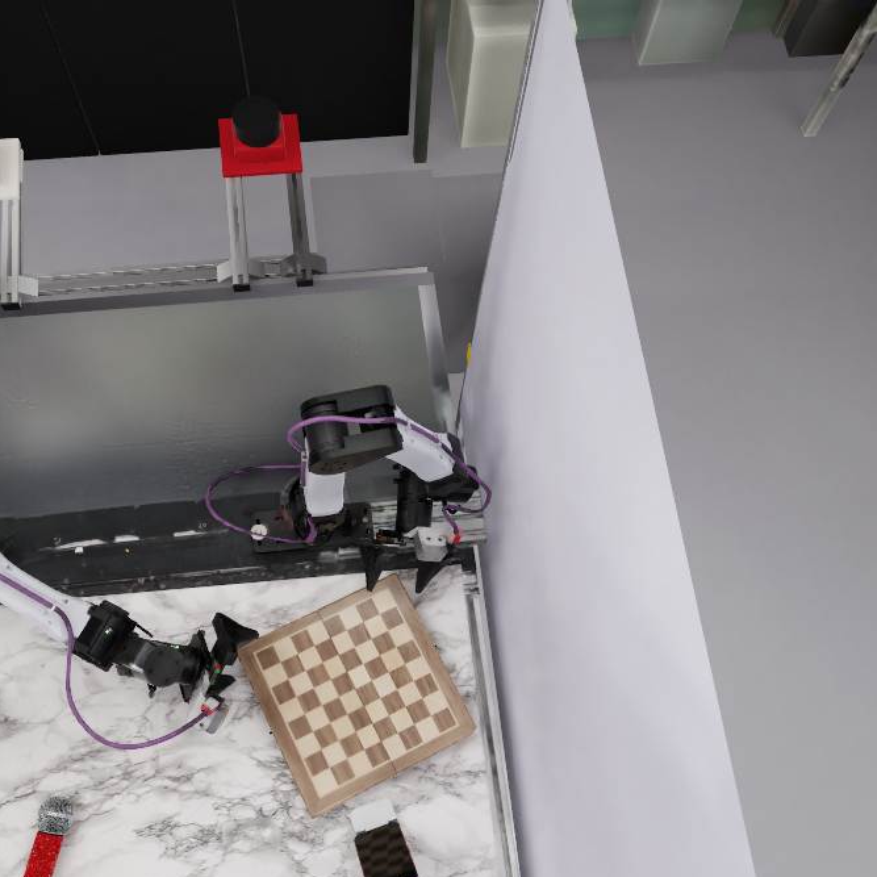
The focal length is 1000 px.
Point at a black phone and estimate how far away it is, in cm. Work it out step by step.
Position in the image: (393, 852)
Endpoints: (361, 869), (410, 850)
Size in the image = √((410 − 361)² + (869 − 850)²) = 53 px
True size ≈ 7.2 cm
Depth = focal length × true size ÷ size in the image = 1000 × 7.2 ÷ 53 = 135.8 cm
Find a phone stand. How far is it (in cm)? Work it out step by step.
Position in the image: (376, 817)
Endpoints: (352, 823), (394, 809)
Size in the image = √((394 − 352)² + (823 − 809)²) = 44 px
True size ≈ 6.7 cm
Depth = focal length × true size ÷ size in the image = 1000 × 6.7 ÷ 44 = 152.3 cm
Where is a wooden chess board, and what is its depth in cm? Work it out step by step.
Position in the image: (379, 660)
Endpoints: (314, 610), (395, 775)
Size in the image = √((395 − 314)² + (775 − 610)²) = 184 px
True size ≈ 29.2 cm
Depth = focal length × true size ÷ size in the image = 1000 × 29.2 ÷ 184 = 158.7 cm
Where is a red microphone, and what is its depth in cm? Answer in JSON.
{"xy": [41, 855], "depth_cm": 146.1}
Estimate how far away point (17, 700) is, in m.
1.58
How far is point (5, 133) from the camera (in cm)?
270.9
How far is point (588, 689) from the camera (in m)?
1.09
